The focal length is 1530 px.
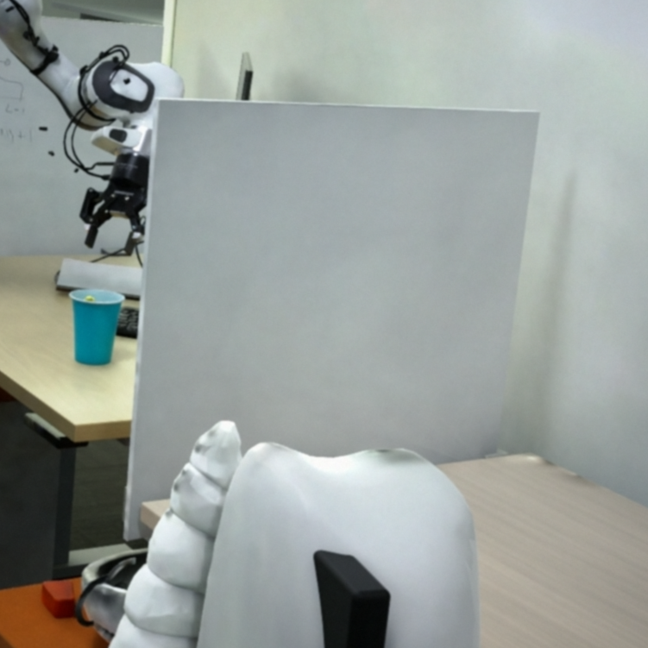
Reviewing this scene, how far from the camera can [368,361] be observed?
7.753 feet

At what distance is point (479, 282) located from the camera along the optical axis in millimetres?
2460

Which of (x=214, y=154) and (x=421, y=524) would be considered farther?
(x=214, y=154)

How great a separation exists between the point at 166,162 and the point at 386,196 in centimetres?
39.1

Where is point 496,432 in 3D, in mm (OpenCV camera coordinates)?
(290, 183, 2566)

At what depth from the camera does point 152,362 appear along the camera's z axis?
213.1 cm

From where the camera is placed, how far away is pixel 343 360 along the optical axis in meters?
2.333

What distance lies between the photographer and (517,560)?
2.092 metres

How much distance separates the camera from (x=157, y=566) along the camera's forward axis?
4.741 ft

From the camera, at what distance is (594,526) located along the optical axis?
225.4 cm

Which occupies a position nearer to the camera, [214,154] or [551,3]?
[214,154]

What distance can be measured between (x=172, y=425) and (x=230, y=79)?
1473 mm

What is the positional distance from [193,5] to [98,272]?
0.719 meters

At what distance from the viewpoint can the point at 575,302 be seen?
2540mm

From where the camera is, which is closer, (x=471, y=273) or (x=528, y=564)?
(x=528, y=564)

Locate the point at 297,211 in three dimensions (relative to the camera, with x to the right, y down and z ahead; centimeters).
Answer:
(-3.9, -16.3, 221.4)

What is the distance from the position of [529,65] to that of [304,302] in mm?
661
